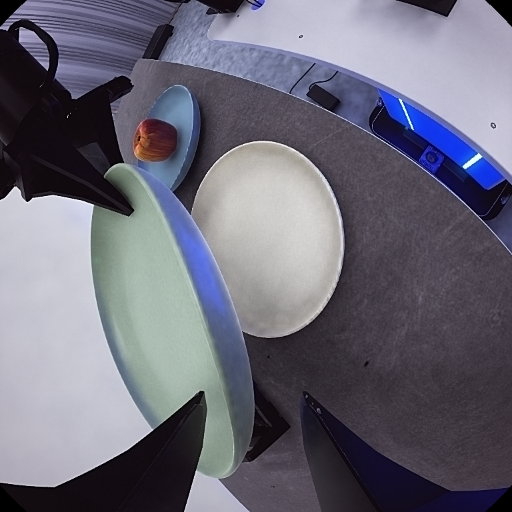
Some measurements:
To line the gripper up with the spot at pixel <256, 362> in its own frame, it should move 0.002 metres to the right and 0.116 metres down.
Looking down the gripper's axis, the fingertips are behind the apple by 0.263 metres.
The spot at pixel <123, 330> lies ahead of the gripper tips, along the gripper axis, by 0.117 metres.
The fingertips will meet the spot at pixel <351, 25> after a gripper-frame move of 0.100 metres to the right, 0.278 metres up and 0.120 metres forward.
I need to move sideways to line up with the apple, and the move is 0.148 metres to the left.
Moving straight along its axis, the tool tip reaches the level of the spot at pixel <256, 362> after 0.193 metres.
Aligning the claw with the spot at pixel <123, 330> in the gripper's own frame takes 0.127 metres to the left and 0.037 metres down.
